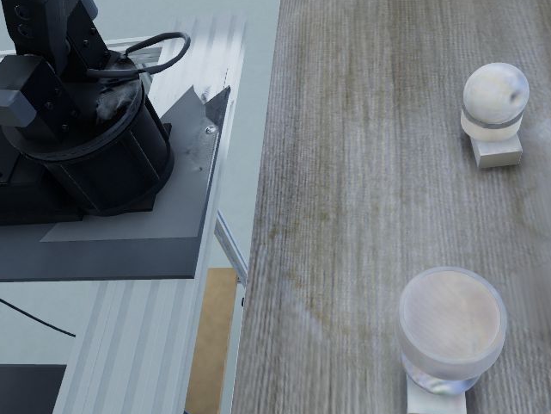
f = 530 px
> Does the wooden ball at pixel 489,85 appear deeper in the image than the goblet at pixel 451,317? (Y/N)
Y
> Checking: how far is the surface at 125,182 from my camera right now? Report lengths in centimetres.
39.1 centimeters
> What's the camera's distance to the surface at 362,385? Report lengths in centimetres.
31.6 centimeters
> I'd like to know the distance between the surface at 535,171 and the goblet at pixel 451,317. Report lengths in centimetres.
17.0 centimeters
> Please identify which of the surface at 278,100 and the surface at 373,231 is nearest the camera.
the surface at 373,231
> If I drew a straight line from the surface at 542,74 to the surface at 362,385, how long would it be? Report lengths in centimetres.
29.0 centimeters
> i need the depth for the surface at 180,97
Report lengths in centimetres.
47.2 centimeters
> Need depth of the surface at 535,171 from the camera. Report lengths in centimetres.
37.4 centimeters
